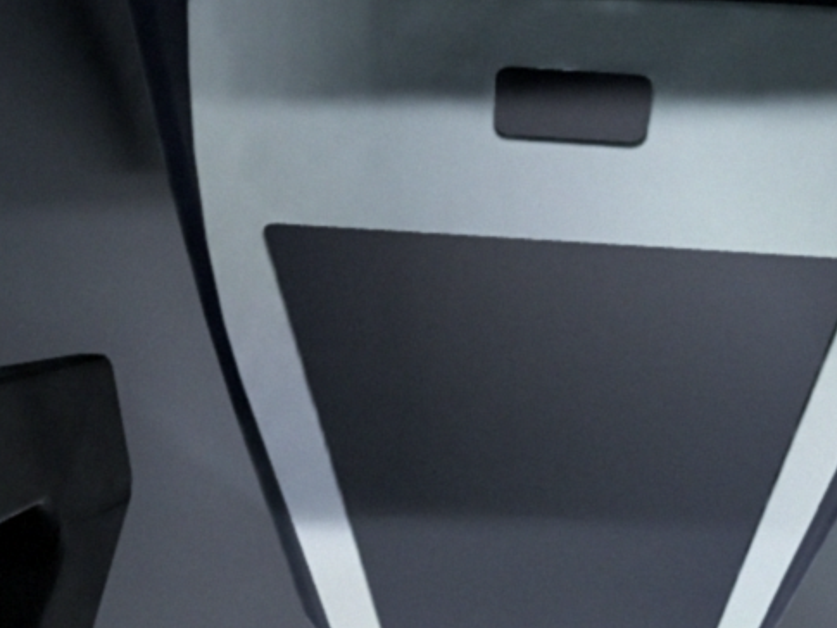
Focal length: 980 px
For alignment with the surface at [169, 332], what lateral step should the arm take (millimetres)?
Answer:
left 40 millimetres
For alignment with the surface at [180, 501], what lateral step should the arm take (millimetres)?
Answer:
left 46 millimetres
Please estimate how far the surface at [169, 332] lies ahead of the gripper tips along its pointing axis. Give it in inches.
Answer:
1.0 inches
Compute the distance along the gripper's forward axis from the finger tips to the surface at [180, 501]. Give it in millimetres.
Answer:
36 millimetres
